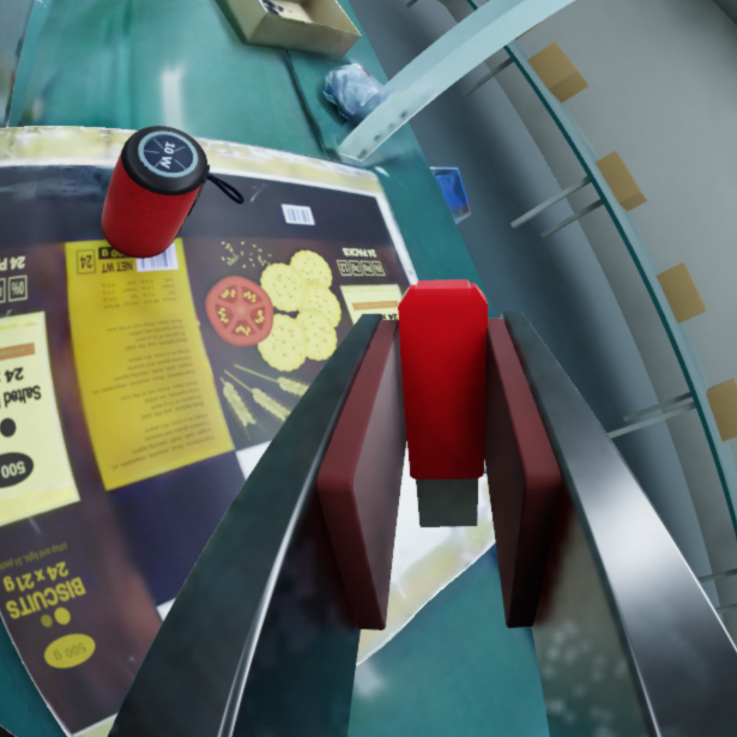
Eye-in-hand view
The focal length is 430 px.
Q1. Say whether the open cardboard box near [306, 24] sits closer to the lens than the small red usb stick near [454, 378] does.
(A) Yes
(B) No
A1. (B)

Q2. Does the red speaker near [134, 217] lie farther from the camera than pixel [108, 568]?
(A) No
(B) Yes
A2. (B)

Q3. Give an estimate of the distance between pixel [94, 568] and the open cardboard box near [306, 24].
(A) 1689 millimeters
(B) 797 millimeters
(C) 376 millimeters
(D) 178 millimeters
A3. (B)

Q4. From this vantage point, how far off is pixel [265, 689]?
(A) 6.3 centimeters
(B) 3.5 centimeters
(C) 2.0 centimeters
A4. (C)

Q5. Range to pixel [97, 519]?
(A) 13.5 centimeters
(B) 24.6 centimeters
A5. (B)

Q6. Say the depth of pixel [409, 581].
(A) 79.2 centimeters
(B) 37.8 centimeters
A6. (B)

